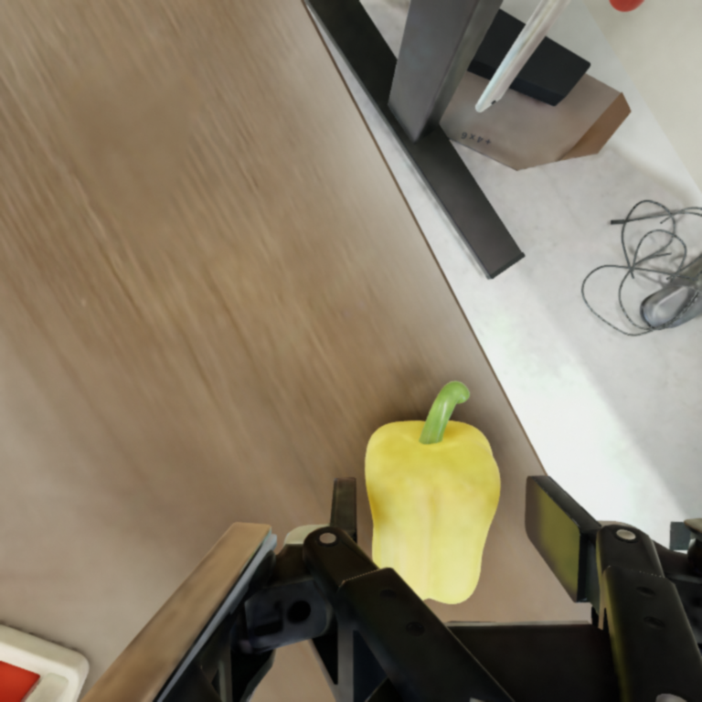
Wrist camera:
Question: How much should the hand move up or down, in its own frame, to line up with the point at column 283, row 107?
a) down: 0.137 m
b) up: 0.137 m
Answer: b

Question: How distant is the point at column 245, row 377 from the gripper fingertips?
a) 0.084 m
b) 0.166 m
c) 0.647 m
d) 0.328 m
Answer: a

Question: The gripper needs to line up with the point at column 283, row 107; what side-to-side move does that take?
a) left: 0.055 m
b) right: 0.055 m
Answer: a

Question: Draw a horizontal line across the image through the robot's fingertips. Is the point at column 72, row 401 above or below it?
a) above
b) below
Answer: a

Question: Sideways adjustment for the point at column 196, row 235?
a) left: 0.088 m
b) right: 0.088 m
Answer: a

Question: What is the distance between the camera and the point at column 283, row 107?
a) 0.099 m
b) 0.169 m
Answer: b

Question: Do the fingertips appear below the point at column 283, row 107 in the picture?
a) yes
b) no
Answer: a

